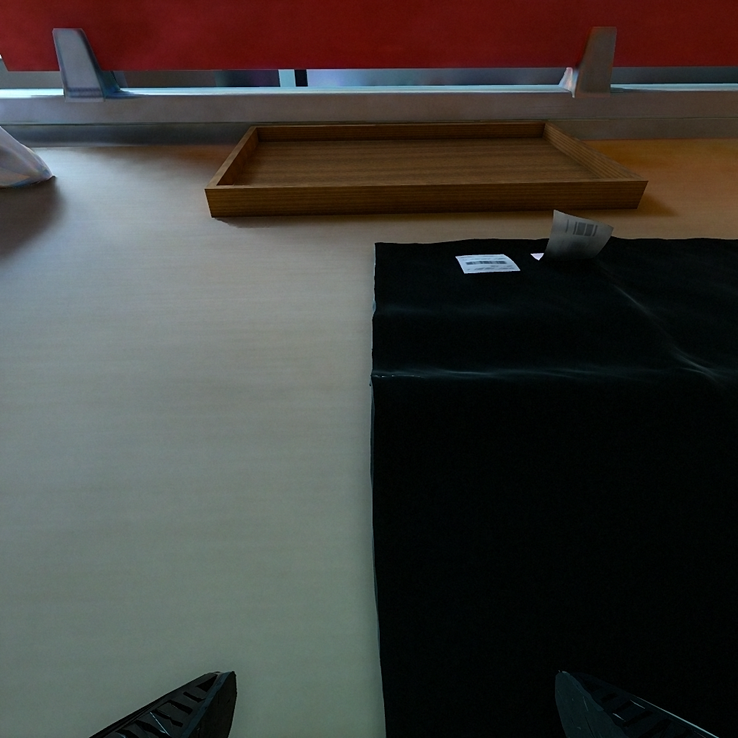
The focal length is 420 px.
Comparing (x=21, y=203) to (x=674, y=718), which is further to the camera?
(x=21, y=203)

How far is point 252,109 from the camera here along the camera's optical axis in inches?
22.04

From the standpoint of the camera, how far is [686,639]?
0.404ft

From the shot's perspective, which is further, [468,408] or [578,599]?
[468,408]

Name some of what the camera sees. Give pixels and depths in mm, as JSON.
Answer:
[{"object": "wooden tray wall", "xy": [551, 189], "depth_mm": 374}]

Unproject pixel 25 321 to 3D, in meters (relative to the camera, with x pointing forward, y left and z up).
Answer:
(0.256, 0.209, 0.029)

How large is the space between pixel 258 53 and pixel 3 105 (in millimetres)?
339

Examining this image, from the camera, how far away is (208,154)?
1.746 feet

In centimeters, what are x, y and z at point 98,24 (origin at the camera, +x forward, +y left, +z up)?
(52.0, 33.5, 42.6)

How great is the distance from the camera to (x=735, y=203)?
0.399 meters

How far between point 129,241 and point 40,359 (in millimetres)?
149

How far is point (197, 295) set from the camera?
0.912ft

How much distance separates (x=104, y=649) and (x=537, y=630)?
13.0cm

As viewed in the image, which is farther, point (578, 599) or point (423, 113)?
point (423, 113)

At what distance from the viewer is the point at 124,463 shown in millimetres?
177

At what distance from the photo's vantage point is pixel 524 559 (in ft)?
0.462

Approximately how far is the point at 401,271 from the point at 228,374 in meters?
0.140

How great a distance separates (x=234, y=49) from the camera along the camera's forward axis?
0.542 metres
